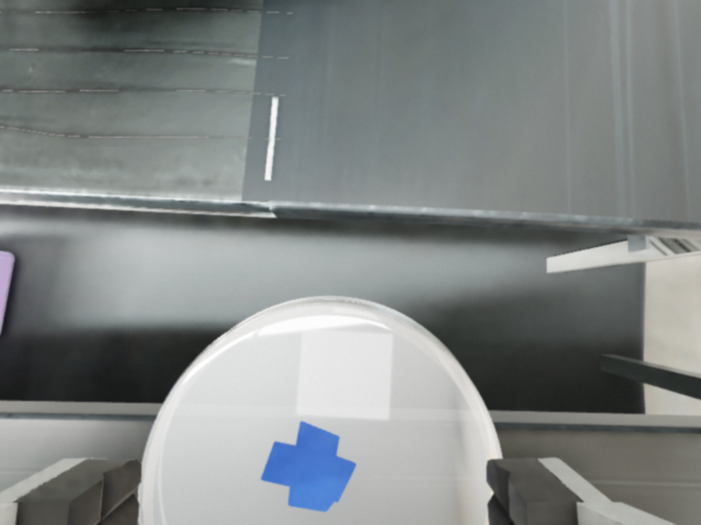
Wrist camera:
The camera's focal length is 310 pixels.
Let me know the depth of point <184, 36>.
10.9 centimetres, roughly.
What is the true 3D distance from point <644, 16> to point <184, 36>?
Close to 15.9 centimetres.
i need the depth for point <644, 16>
10.2 centimetres, roughly.
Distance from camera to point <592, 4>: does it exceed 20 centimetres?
No
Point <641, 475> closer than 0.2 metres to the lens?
Yes
